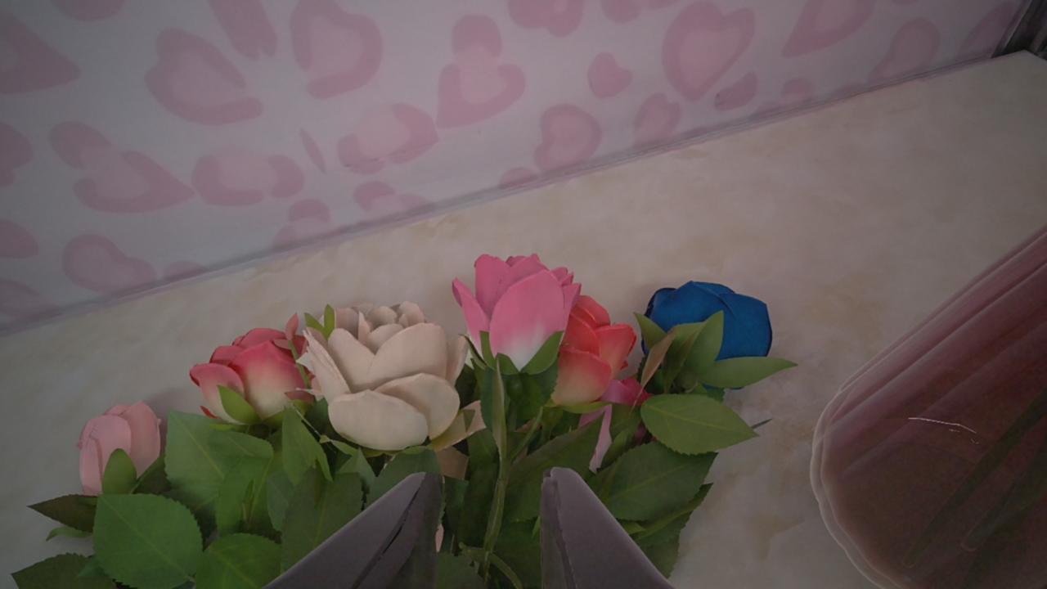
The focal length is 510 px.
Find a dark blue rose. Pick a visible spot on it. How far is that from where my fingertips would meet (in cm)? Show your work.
Where the fingertips would meet: at (497, 515), depth ~ 7.5 cm
Dark blue rose: at (680, 354), depth ~ 21.9 cm
Ahead = object depth - fingertip depth = 21.9 - 7.5 = 14.4 cm
Right of the fingertips ~ 7.1 cm
Down from the fingertips ~ -0.7 cm
Straight-line distance = sqrt(ahead**2 + right**2 + down**2) = sqrt(14.4**2 + 7.1**2 + (-0.7)**2) = 16.1 cm
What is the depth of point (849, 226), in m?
0.33
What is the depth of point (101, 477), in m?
0.26
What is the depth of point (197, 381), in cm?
26.7
